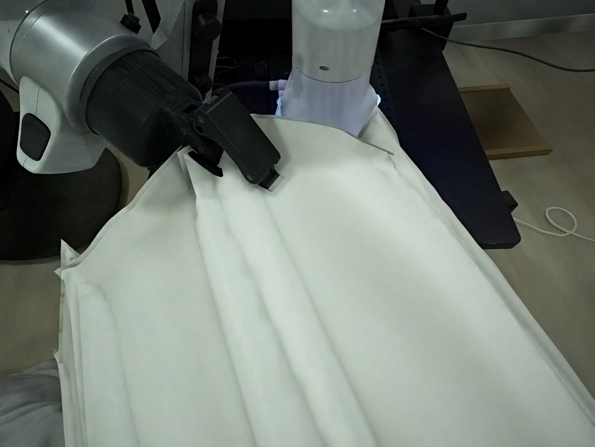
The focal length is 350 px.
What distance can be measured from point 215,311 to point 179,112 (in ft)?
0.439

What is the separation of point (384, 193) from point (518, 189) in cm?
158.4

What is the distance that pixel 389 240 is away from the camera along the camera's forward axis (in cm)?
23.1

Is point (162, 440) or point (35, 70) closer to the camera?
point (162, 440)

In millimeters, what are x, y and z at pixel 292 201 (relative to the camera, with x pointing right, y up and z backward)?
(-3, 15, -244)

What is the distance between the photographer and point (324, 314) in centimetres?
20.5

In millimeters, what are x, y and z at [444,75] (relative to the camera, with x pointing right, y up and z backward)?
(317, 317, -764)

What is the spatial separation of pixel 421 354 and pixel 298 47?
15.25 inches

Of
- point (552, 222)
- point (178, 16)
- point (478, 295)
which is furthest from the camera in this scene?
point (552, 222)

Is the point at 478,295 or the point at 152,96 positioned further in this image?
the point at 152,96

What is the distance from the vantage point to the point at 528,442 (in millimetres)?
172

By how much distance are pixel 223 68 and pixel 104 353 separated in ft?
2.169

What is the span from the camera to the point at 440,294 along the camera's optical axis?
212 millimetres

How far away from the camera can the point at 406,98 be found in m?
0.724

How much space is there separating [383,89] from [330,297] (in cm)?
61.7

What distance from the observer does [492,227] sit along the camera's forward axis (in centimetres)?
55.3

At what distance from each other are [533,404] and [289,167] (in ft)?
0.654

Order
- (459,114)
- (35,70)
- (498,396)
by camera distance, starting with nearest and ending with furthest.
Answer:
1. (498,396)
2. (35,70)
3. (459,114)

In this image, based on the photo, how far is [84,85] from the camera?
0.246 meters

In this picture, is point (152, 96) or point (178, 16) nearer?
point (152, 96)

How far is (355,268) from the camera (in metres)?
0.224

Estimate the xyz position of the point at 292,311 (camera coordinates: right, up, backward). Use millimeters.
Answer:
(-3, -49, -199)

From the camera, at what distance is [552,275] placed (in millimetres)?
1329
